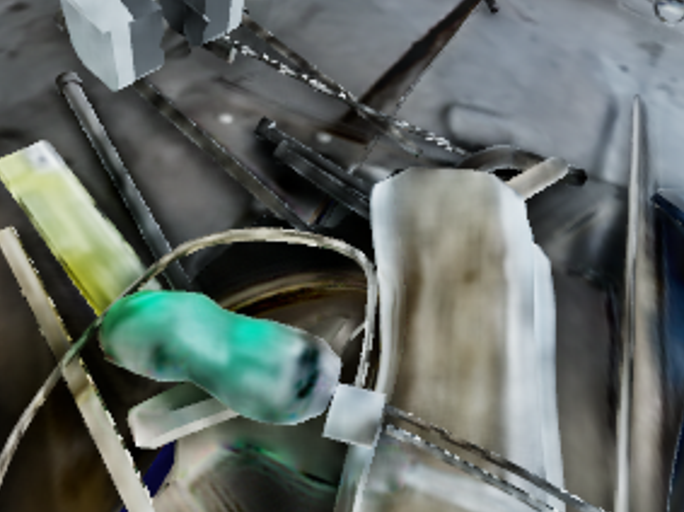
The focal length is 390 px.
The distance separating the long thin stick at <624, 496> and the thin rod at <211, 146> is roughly 0.155 m.
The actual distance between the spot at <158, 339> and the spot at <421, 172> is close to 0.090 m.
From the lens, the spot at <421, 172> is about 0.128 m away.
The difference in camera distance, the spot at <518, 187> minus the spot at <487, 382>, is 0.054 m.
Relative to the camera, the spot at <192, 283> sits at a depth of 0.107 m.
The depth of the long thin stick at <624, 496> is 0.126 m.
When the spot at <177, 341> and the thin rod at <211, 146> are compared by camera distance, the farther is the thin rod at <211, 146>.
